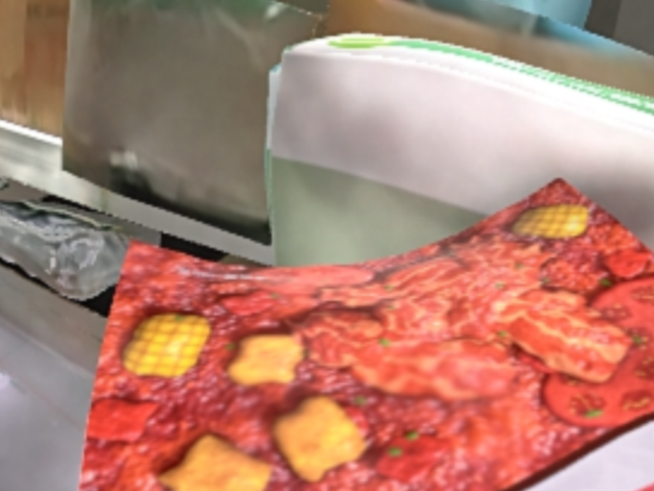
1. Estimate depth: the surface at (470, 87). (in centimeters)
17.9
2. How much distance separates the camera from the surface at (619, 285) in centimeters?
13.5
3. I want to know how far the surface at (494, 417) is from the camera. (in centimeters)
10.8
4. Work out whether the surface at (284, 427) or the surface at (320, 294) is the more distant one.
surface at (320, 294)
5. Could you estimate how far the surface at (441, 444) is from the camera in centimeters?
10.3
